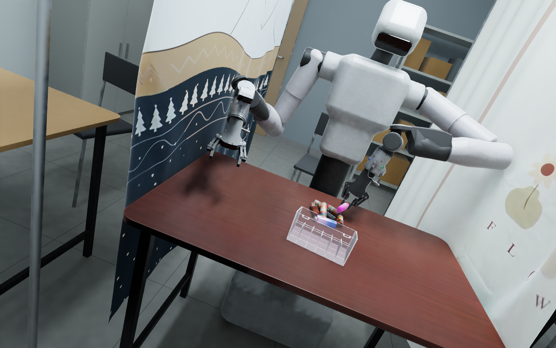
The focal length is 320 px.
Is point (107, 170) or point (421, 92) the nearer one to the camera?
point (421, 92)

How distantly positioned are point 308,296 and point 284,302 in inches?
26.50

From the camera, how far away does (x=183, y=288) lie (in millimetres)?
1521

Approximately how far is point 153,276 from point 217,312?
372 mm

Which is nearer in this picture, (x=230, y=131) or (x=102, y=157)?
(x=230, y=131)

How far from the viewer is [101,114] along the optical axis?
1.30 m

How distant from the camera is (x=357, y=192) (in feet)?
3.58

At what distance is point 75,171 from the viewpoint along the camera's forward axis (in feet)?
7.23

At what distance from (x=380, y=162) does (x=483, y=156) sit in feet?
1.01

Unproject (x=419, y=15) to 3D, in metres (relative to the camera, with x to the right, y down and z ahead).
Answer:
(0.457, -0.510, 1.038)

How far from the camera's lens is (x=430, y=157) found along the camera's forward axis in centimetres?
103.2

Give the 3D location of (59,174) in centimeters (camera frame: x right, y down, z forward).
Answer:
(-143.0, 0.4, 211.0)

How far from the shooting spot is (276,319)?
138.0cm

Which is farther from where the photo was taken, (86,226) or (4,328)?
(86,226)

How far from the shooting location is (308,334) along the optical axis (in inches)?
54.12

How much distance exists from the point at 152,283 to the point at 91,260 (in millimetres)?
317

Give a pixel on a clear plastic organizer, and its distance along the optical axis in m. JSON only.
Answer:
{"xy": [332, 249], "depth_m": 0.873}

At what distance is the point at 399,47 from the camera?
3.484 ft
